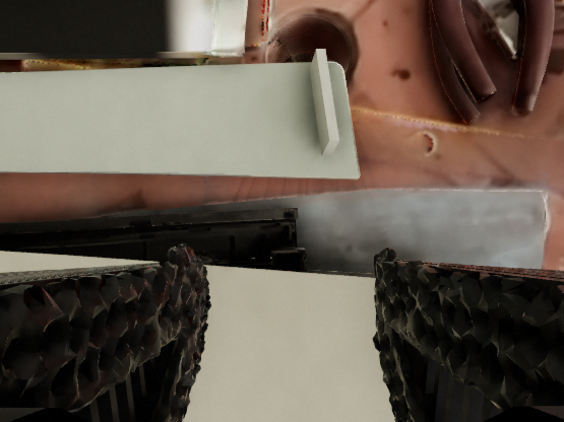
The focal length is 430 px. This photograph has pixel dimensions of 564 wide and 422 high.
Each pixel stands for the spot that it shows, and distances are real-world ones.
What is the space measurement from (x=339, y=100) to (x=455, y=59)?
2.10 inches

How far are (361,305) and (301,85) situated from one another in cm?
10.1

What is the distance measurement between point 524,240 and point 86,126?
20.2cm

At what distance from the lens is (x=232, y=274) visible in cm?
15.6

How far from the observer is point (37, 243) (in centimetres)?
18.9

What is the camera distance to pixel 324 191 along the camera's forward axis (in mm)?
195

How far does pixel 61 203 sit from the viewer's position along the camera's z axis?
0.658ft

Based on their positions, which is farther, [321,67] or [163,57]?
[163,57]

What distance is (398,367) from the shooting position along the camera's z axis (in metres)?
0.076

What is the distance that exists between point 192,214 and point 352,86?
0.092 meters

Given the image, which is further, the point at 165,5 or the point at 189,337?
the point at 165,5

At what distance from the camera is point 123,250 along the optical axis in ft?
0.616

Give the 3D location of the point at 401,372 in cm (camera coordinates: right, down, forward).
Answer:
(2.0, 2.7, 7.3)

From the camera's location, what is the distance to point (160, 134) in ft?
0.645

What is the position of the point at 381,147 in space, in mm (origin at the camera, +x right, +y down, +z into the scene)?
(45, -29, 195)

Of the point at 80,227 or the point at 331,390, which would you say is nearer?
the point at 331,390

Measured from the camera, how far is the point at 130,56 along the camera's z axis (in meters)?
0.199
